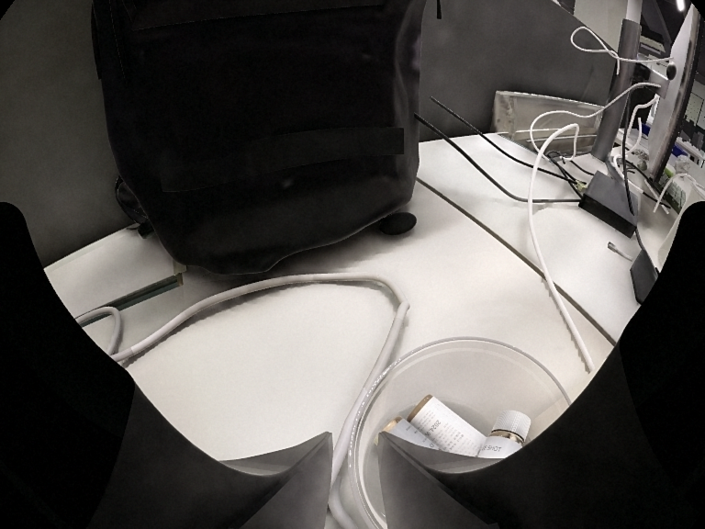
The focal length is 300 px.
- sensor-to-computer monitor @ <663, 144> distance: 26.5 cm
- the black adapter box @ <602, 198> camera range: 36.0 cm
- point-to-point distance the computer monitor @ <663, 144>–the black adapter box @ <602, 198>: 16.7 cm
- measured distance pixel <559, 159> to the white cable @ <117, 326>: 121.4 cm
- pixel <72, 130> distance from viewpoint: 22.7 cm
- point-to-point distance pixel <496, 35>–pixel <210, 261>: 67.9 cm
